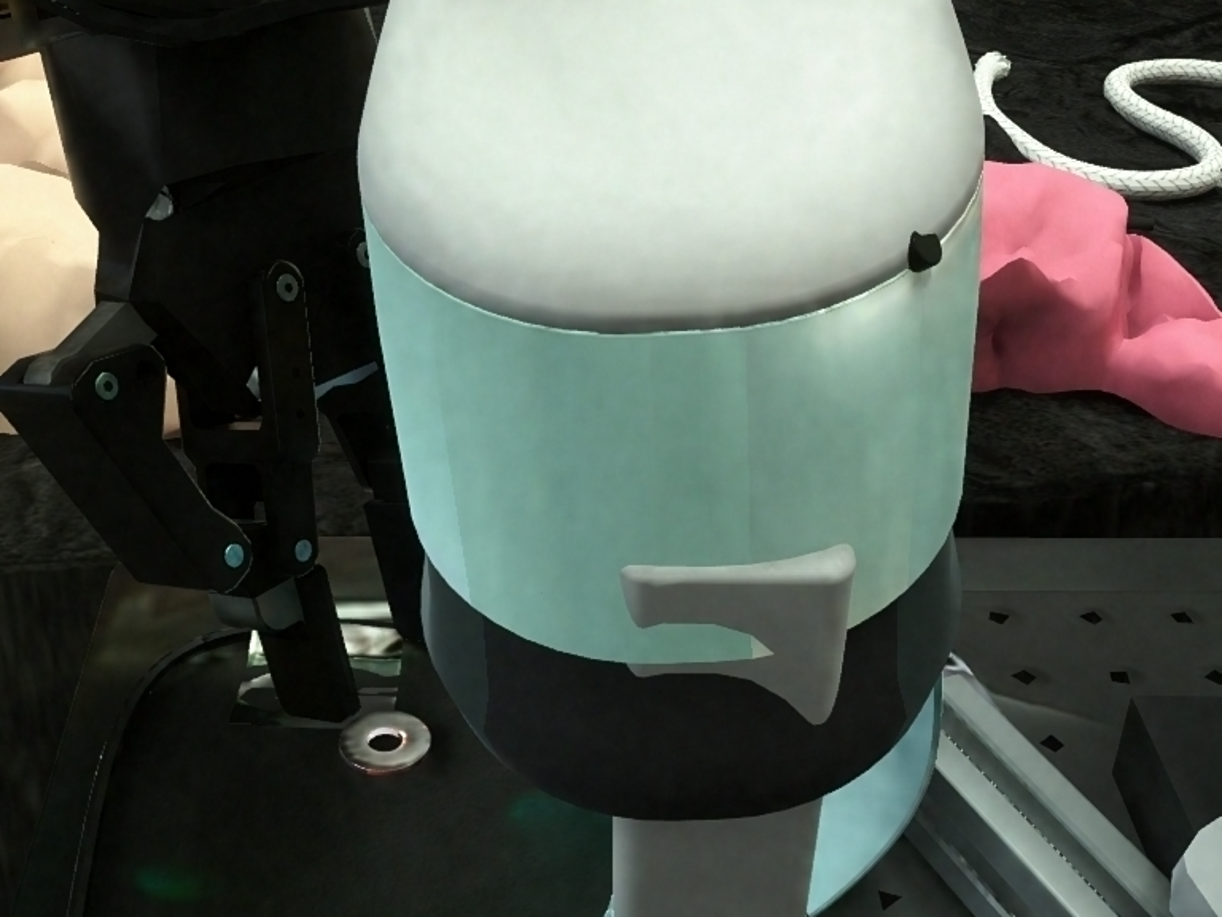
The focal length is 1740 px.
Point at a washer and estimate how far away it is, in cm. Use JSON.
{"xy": [355, 747], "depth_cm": 42.5}
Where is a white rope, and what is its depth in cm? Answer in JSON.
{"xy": [1127, 75], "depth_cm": 94.7}
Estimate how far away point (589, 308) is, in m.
0.21
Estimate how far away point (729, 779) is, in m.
0.26
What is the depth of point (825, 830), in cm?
38.2
